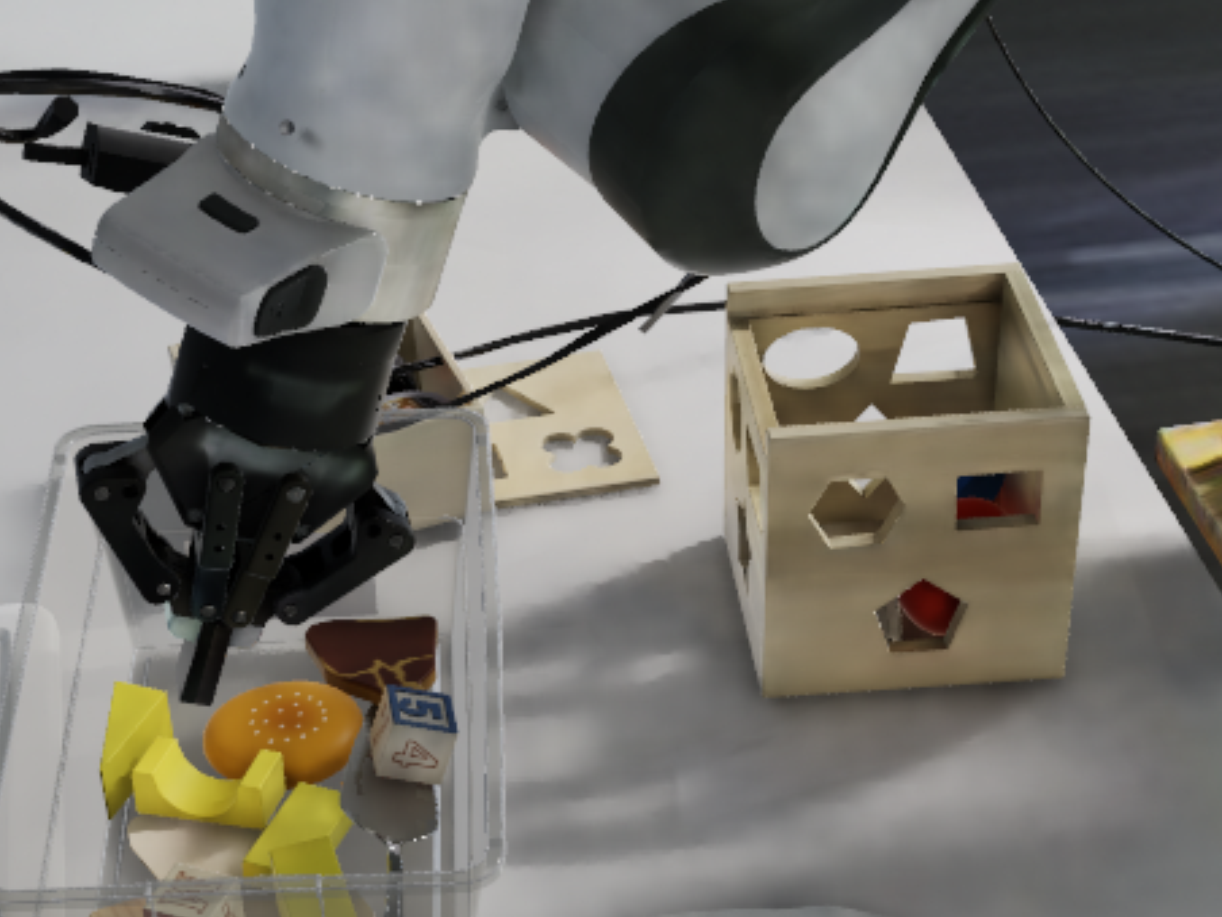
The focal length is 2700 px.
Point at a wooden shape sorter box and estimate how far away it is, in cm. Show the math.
Pixel: (815, 618)
Edges: (894, 270), (922, 687)
Size in pixels = √((922 − 894)² + (687 − 270)²) = 418 px
Physical size ≈ 19.7 cm
Distance = focal length × physical size / size in pixels = 2700 × 19.7 / 418 = 127.2 cm
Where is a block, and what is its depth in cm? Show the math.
Pixel: (417, 720)
Edges: (406, 781), (421, 690)
Size in pixels = √((421 − 406)² + (781 − 690)²) = 92 px
Physical size ≈ 4.1 cm
Distance = focal length × physical size / size in pixels = 2700 × 4.1 / 92 = 120.3 cm
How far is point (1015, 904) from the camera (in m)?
1.127
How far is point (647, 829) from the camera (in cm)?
117.7
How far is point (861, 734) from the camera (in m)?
1.222
